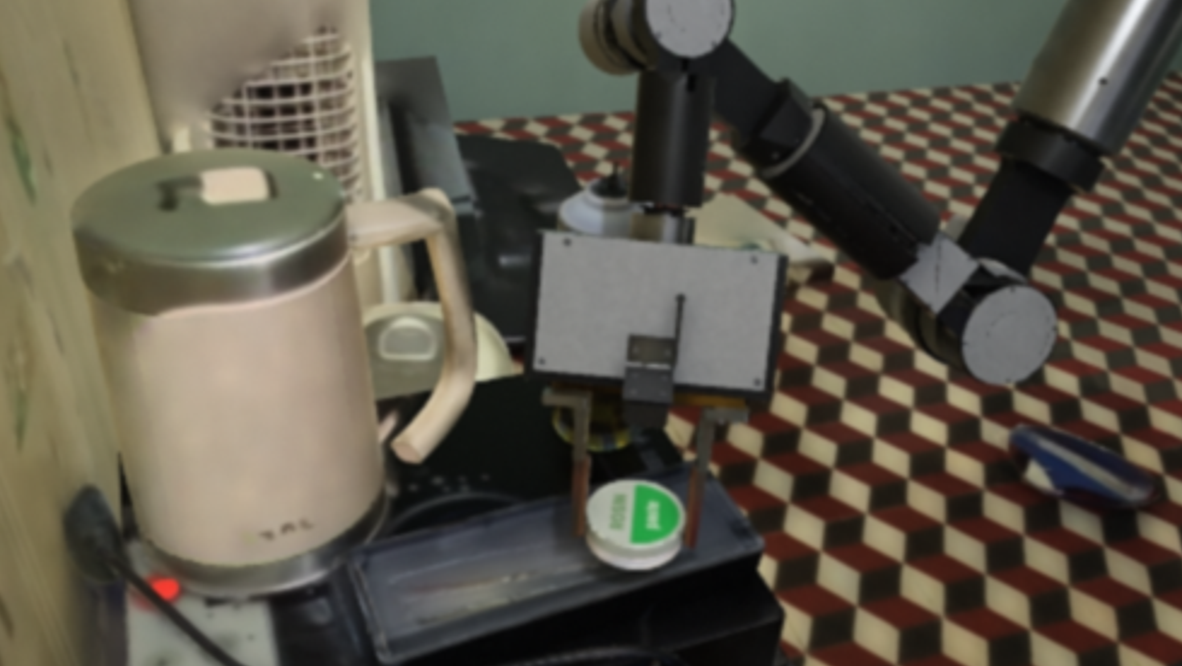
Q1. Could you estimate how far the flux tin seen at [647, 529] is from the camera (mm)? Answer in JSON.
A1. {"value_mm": 635}

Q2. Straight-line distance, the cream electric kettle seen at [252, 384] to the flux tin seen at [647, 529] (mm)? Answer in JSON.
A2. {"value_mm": 236}

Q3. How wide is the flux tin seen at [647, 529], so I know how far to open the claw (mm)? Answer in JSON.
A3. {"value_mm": 59}

